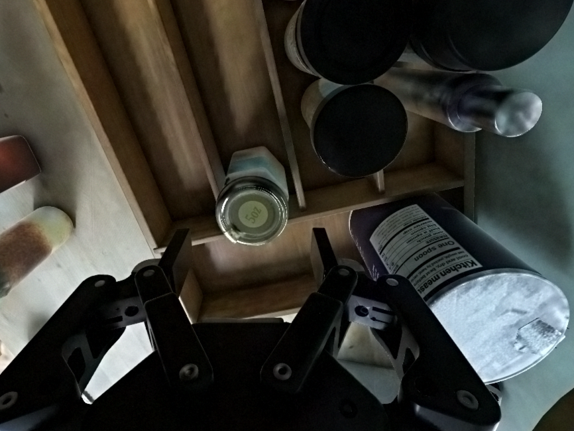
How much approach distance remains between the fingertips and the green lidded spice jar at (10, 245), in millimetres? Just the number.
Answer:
46
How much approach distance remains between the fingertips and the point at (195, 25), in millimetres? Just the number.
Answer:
103
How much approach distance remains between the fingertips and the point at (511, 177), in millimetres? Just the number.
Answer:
36
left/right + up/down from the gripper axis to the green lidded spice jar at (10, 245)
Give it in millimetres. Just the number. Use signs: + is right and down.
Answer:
[-191, 37]
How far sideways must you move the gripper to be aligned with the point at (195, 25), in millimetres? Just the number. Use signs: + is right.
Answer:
-44
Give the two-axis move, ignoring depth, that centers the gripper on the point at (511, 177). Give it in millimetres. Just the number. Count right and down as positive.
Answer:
[175, -23]
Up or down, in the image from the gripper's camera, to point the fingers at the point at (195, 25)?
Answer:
up
